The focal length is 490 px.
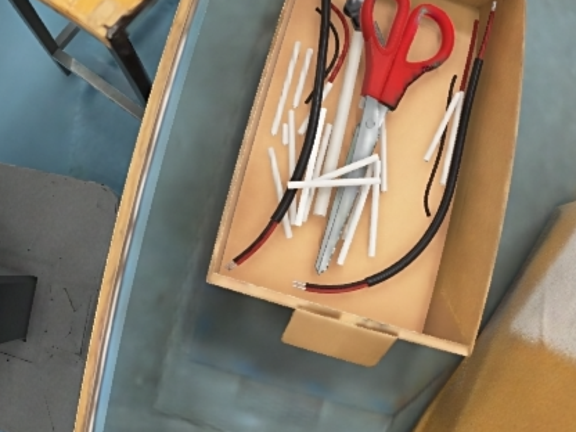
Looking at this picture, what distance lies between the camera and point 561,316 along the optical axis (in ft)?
0.698

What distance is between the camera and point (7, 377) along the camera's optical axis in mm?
765

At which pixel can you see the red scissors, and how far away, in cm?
(381, 87), 27.1 cm

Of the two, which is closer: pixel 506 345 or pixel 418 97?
pixel 506 345

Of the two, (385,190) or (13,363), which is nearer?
(385,190)

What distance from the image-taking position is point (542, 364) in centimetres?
20.1

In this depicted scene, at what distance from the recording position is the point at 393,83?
27.3 cm

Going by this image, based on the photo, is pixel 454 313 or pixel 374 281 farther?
pixel 374 281

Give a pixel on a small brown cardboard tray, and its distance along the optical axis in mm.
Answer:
[453, 256], 263 mm

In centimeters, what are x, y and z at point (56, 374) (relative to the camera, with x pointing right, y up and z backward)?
(-41.0, -27.8, -77.5)

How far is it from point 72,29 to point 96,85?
15.7 cm

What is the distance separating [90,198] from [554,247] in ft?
2.460

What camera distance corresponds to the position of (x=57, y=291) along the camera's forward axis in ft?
2.603

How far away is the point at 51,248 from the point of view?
80.1cm

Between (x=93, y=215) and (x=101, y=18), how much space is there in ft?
1.248

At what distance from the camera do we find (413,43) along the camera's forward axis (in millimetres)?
292

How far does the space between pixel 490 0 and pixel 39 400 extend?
0.888 meters

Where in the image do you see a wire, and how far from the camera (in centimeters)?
[321, 67], 27.8 centimeters

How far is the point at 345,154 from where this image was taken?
0.918 feet

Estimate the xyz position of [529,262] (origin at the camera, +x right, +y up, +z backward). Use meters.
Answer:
(0.149, -0.026, -0.279)
